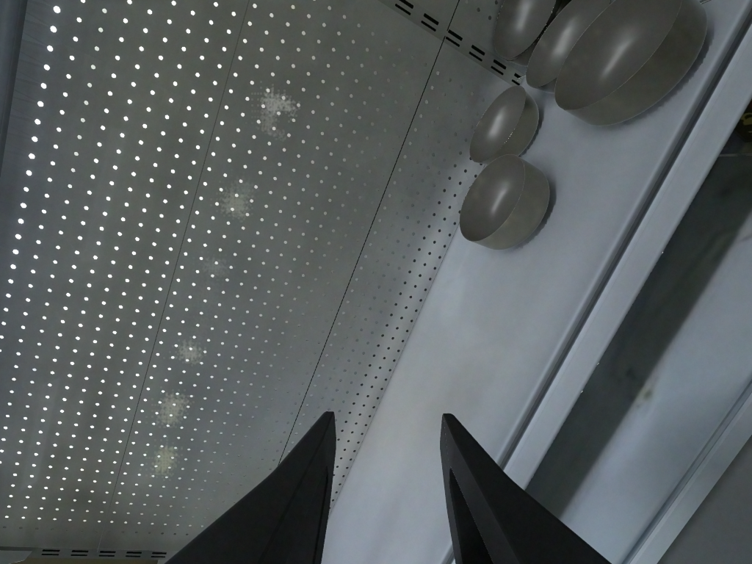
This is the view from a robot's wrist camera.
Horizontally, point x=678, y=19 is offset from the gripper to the right.
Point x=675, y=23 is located forty-two centimetres from the end effector's fingertips.
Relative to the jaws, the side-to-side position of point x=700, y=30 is twenty-nine centimetres right.
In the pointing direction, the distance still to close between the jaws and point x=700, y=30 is twenty-nine centimetres.
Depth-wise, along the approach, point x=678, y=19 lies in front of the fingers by twenty-eight centimetres.
